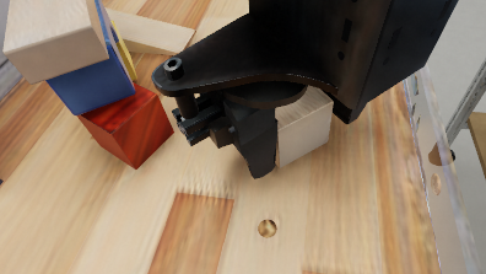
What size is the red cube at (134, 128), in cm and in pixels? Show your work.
Real size ~ 3.2 cm
Opposite edges: (114, 102), (153, 152)
Size in pixels = sqrt((153 - 114)**2 + (152 - 102)**2) = 63 px
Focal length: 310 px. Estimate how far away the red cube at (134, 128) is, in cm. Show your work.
Distance from the camera = focal length * real size / size in pixels = 310 * 3.2 / 63 = 15.7 cm
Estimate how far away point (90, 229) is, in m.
0.139
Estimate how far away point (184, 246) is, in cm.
12.9
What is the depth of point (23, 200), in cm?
15.2
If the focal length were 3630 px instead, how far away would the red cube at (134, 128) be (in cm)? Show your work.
Distance from the camera = focal length * real size / size in pixels = 3630 * 3.2 / 63 = 184.4 cm
